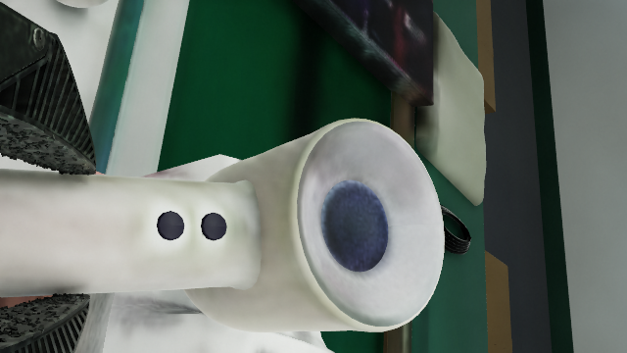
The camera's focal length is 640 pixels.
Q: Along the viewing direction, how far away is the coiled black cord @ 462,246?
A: The depth is 42.0 inches.
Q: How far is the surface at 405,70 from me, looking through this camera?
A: Maybe 37.2 inches.
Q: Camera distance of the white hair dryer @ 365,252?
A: I'd say 9.6 inches.
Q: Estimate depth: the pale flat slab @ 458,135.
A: Maybe 44.2 inches.
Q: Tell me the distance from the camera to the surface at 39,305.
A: About 7.1 inches.
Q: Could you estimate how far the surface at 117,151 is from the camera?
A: The surface at 117,151 sits about 21.6 inches away.
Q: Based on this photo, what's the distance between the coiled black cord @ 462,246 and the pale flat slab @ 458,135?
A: About 7.8 inches.
